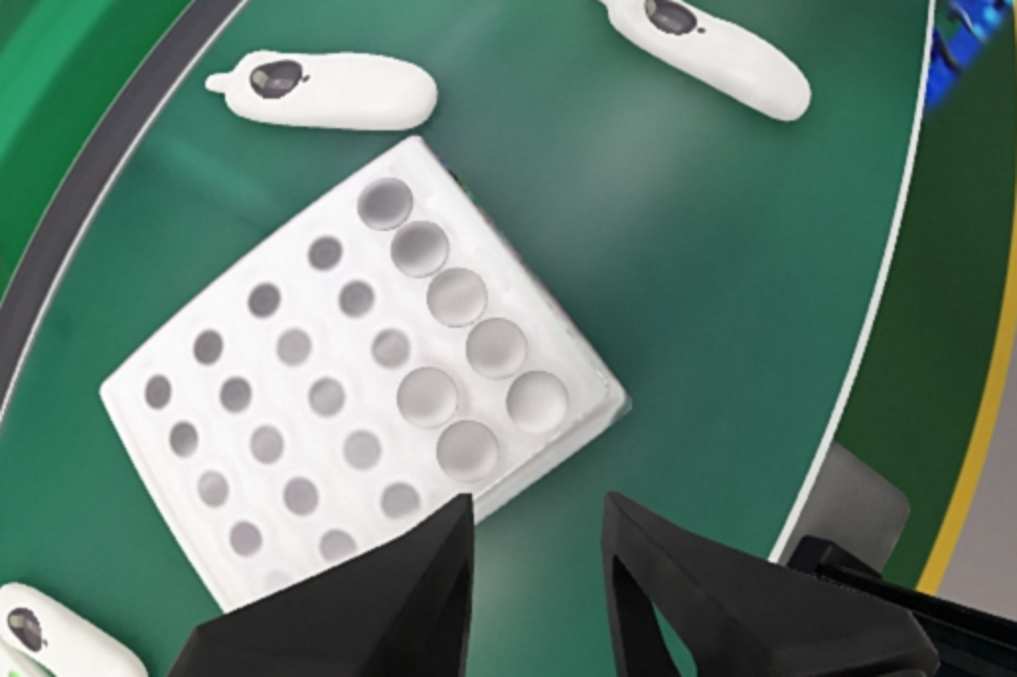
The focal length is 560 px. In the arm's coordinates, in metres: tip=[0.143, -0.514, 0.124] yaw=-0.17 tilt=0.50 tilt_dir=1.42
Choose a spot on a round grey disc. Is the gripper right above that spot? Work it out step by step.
Round grey disc: pixel (474, 458)
Spot straight below the gripper: (532, 490)
Offset right in the picture ~ -0.018 m
Offset up in the picture ~ 0.012 m
Picture right, in the arm's axes = (cos(yaw), sin(yaw)) = (cos(-0.17), sin(-0.17)) = (0.986, -0.169)
Picture up, in the arm's axes = (-sin(yaw), cos(yaw)) = (0.169, 0.986)
Move = offset right * picture right + offset up * picture up = -0.018 * (0.986, -0.169) + 0.012 * (0.169, 0.986) = (-0.016, 0.015) m
Goal = tip + move = (0.143, -0.514) + (-0.016, 0.015) = (0.127, -0.499) m
Length of the move = sqrt((-0.016)**2 + 0.015**2) = 0.022 m
Lined up (within 0.02 m)? 0.022 >= 0.02, so no
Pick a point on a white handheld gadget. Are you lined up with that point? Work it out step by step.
White handheld gadget: pixel (344, 79)
Spot straight below the gripper: (532, 490)
Offset right in the picture ~ -0.078 m
Offset up in the picture ~ 0.163 m
Picture right, in the arm's axes = (cos(yaw), sin(yaw)) = (cos(-0.17), sin(-0.17)) = (0.986, -0.169)
Picture up, in the arm's axes = (-sin(yaw), cos(yaw)) = (0.169, 0.986)
Move = offset right * picture right + offset up * picture up = -0.078 * (0.986, -0.169) + 0.163 * (0.169, 0.986) = (-0.049, 0.174) m
Goal = tip + move = (0.143, -0.514) + (-0.049, 0.174) = (0.094, -0.340) m
Length of the move = sqrt((-0.049)**2 + 0.174**2) = 0.181 m
Lined up (within 0.02 m)? 0.181 >= 0.02, so no
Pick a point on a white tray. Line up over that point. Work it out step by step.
White tray: pixel (293, 368)
Spot straight below the gripper: (532, 490)
Offset right in the picture ~ -0.080 m
Offset up in the picture ~ 0.040 m
Picture right, in the arm's axes = (cos(yaw), sin(yaw)) = (cos(-0.17), sin(-0.17)) = (0.986, -0.169)
Picture up, in the arm's axes = (-sin(yaw), cos(yaw)) = (0.169, 0.986)
Move = offset right * picture right + offset up * picture up = -0.080 * (0.986, -0.169) + 0.040 * (0.169, 0.986) = (-0.072, 0.053) m
Goal = tip + move = (0.143, -0.514) + (-0.072, 0.053) = (0.071, -0.461) m
Length of the move = sqrt((-0.072)**2 + 0.053**2) = 0.089 m
Already lined up (within 0.02 m)? 0.089 >= 0.02, so no
